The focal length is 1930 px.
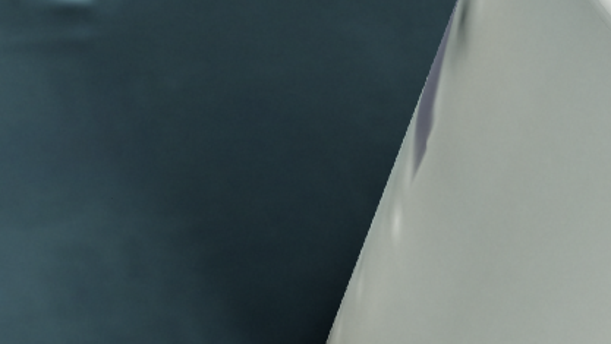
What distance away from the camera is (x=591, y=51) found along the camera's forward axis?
0.146 meters

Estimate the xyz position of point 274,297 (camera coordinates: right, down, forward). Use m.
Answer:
(-0.004, 0.014, 0.219)

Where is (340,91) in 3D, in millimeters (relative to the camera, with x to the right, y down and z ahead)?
(4, -10, 242)

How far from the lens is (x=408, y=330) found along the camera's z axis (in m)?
0.184

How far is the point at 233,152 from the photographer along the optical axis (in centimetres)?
23.1

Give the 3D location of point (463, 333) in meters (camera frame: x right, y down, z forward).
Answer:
(0.014, 0.015, 0.175)

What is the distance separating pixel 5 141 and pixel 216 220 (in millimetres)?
26

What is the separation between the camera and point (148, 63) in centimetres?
23.5

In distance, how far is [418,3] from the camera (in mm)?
256

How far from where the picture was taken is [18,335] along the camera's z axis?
206mm

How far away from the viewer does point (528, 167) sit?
0.518 feet

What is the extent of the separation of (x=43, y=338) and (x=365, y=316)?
0.036 meters

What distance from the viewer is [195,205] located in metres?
0.224

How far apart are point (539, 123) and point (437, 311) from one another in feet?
0.095

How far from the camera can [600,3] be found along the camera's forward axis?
0.459 feet
